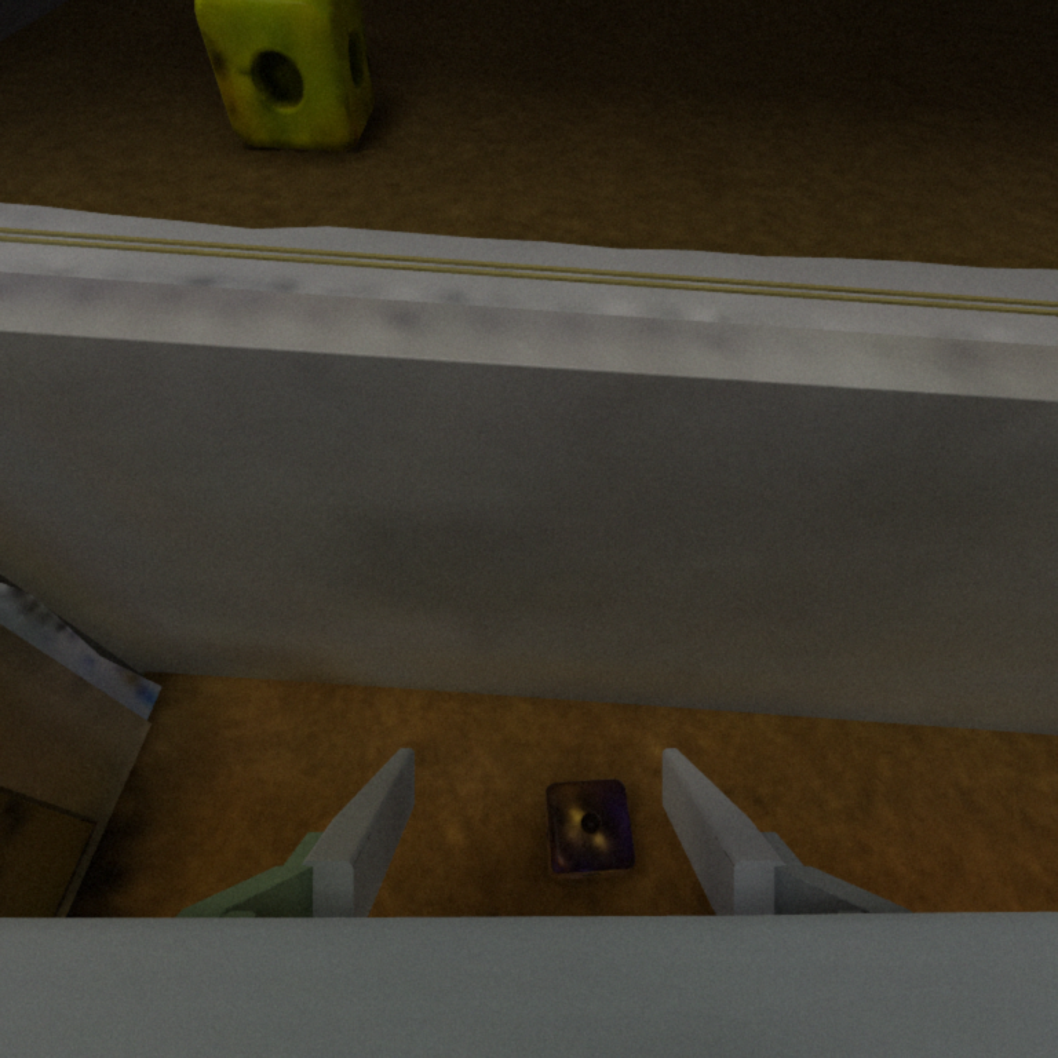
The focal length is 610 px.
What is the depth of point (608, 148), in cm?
19.4
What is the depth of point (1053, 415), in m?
0.137
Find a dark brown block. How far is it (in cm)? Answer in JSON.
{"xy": [584, 809], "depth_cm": 27.2}
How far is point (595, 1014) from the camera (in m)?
0.073
